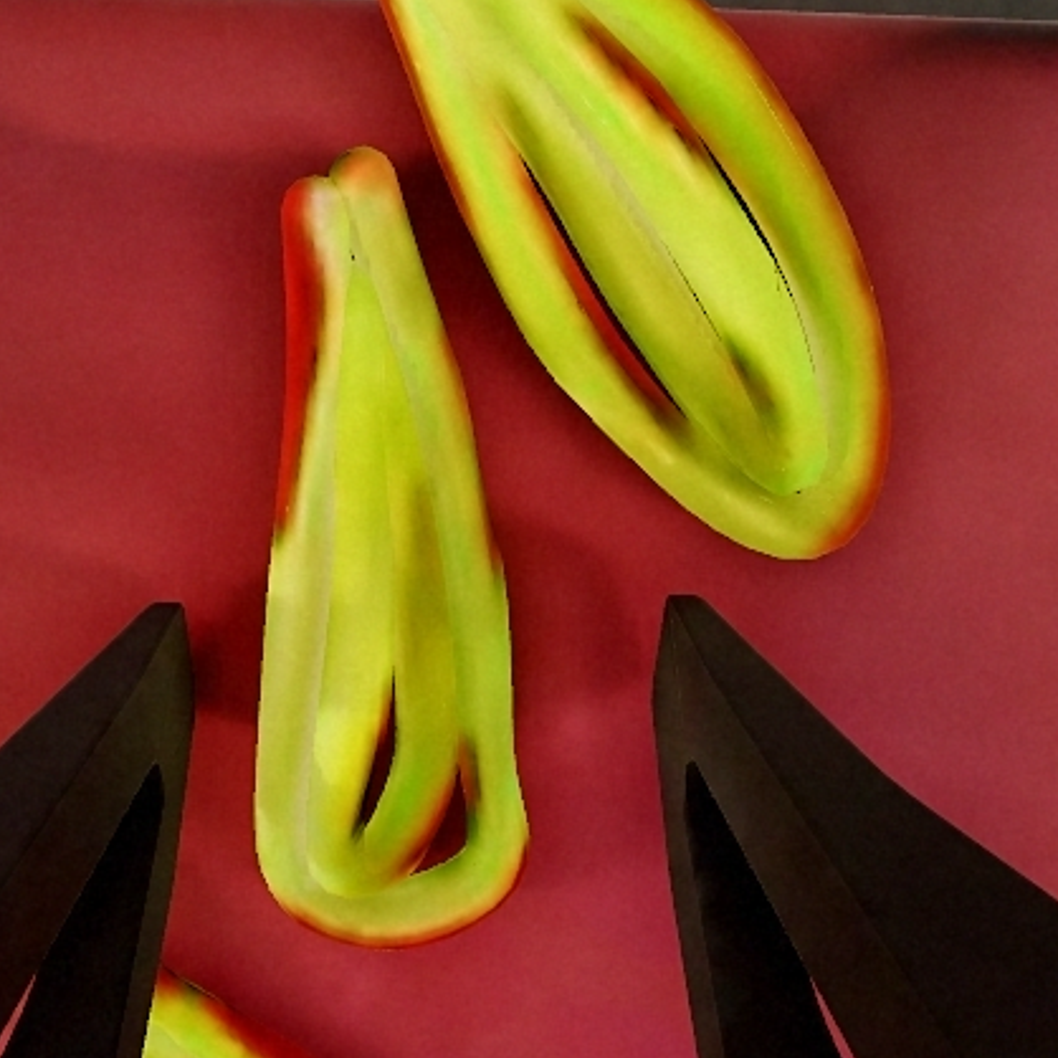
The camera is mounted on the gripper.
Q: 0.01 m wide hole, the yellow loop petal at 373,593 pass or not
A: no
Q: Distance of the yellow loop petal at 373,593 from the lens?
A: about 0.102 m
